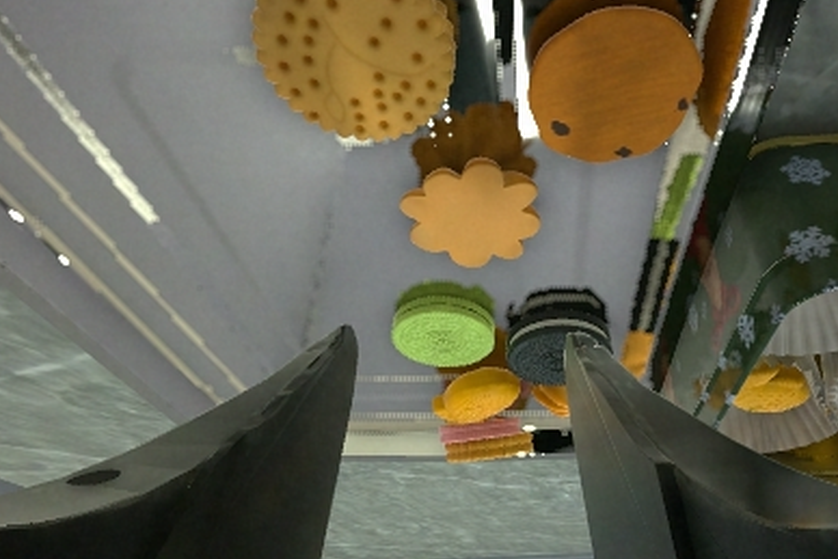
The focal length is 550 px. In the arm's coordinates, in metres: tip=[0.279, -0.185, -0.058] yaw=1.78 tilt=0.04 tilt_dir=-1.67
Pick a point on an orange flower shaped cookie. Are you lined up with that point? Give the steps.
Orange flower shaped cookie: pixel (499, 203)
Going straight down, the gripper lands at: (463, 206)
Gap right in the image ≈ 0.011 m
Gap up in the image ≈ 0.002 m
Image right, in the arm's axes = (cos(yaw), sin(yaw)) = (cos(1.78), sin(1.78)) = (-0.208, 0.978)
Image up, in the arm's axes = (-sin(yaw), cos(yaw)) = (-0.978, -0.208)
Move = gap right × image right + gap up × image up = 0.011 × (-0.208, 0.978) + 0.002 × (-0.978, -0.208) = (-0.004, 0.010) m
Target = tip + move = (0.279, -0.185) + (-0.004, 0.010) = (0.275, -0.175) m
Distance to move = √((-0.004)² + 0.010²) = 0.011 m
Lined up (within 0.02 m)? 0.011 < 0.02, so yes
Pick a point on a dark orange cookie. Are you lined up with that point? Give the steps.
Dark orange cookie: pixel (614, 59)
Going straight down, the gripper lands at: (463, 206)
Gap right in the image ≈ 0.037 m
Gap up in the image ≈ 0.045 m
Image right, in the arm's axes = (cos(yaw), sin(yaw)) = (cos(1.78), sin(1.78)) = (-0.208, 0.978)
Image up, in the arm's axes = (-sin(yaw), cos(yaw)) = (-0.978, -0.208)
Move = gap right × image right + gap up × image up = 0.037 × (-0.208, 0.978) + 0.045 × (-0.978, -0.208) = (-0.052, 0.027) m
Target = tip + move = (0.279, -0.185) + (-0.052, 0.027) = (0.227, -0.158) m
Distance to move = √((-0.052)² + 0.027²) = 0.059 m
Lined up (within 0.02 m)? 0.059 ≥ 0.02, so no
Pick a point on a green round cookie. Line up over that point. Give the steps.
Green round cookie: pixel (463, 337)
Going straight down, the gripper lands at: (463, 206)
Gap right in the image ≈ -0.003 m
Gap up in the image ≈ -0.083 m
Image right, in the arm's axes = (cos(yaw), sin(yaw)) = (cos(1.78), sin(1.78)) = (-0.208, 0.978)
Image up, in the arm's axes = (-sin(yaw), cos(yaw)) = (-0.978, -0.208)
Move = gap right × image right + gap up × image up = -0.003 × (-0.208, 0.978) + (-0.083) × (-0.978, -0.208) = (0.082, 0.014) m
Target = tip + move = (0.279, -0.185) + (0.082, 0.014) = (0.361, -0.171) m
Distance to move = √(0.082² + 0.014²) = 0.083 m
Lined up already (within 0.02 m)? 0.083 ≥ 0.02, so no
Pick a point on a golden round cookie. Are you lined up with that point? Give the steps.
Golden round cookie: pixel (338, 48)
Going straight down, the gripper lands at: (463, 206)
Gap right in the image ≈ -0.029 m
Gap up in the image ≈ 0.047 m
Image right, in the arm's axes = (cos(yaw), sin(yaw)) = (cos(1.78), sin(1.78)) = (-0.208, 0.978)
Image up, in the arm's axes = (-sin(yaw), cos(yaw)) = (-0.978, -0.208)
Move = gap right × image right + gap up × image up = -0.029 × (-0.208, 0.978) + 0.047 × (-0.978, -0.208) = (-0.040, -0.038) m
Target = tip + move = (0.279, -0.185) + (-0.040, -0.038) = (0.239, -0.223) m
Distance to move = √((-0.040)² + (-0.038)²) = 0.055 m
Lined up (within 0.02 m)? 0.055 ≥ 0.02, so no
